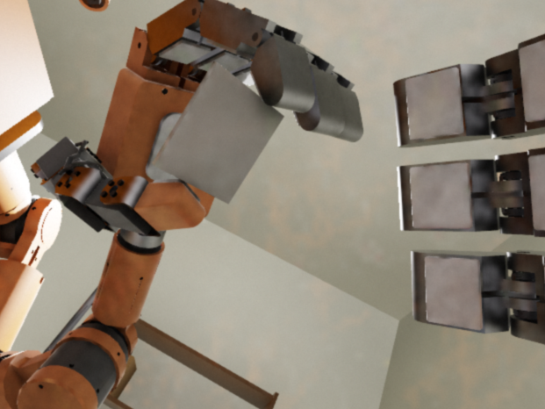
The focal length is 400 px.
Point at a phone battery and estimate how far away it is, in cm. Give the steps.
Location: (210, 162)
Opposite edges: (189, 184), (249, 88)
Size in pixels = √((249 - 189)² + (184 - 88)²) = 113 px
Real size ≈ 6.3 cm
Distance = focal length · real size / size in pixels = 400 · 6.3 / 113 = 22.3 cm
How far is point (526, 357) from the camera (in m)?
1.415
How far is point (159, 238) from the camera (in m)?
0.381
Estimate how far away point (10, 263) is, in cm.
61.5
